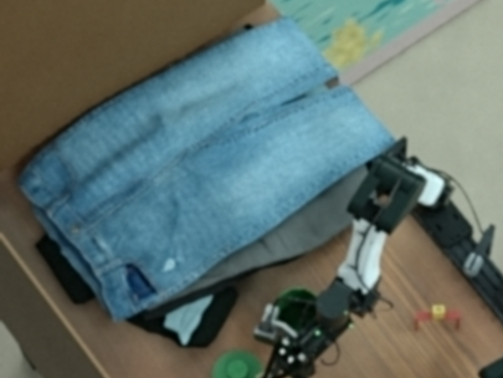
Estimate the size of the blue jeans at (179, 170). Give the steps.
Actual span ≈ 65.7 cm
Opposite edges: (61, 251), (334, 66)
Apparent span = √((334 − 61)² + (251 − 66)²) = 330 px
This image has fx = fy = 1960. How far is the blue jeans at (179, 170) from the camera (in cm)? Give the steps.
Depth = focal length × actual span ÷ apparent span = 1960 × 65.7 ÷ 330 = 390.2 cm
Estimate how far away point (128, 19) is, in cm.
370.3
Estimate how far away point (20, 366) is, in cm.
442.8
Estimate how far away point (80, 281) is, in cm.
371.0
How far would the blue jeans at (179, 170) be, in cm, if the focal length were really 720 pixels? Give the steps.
Depth = focal length × actual span ÷ apparent span = 720 × 65.7 ÷ 330 = 143.3 cm
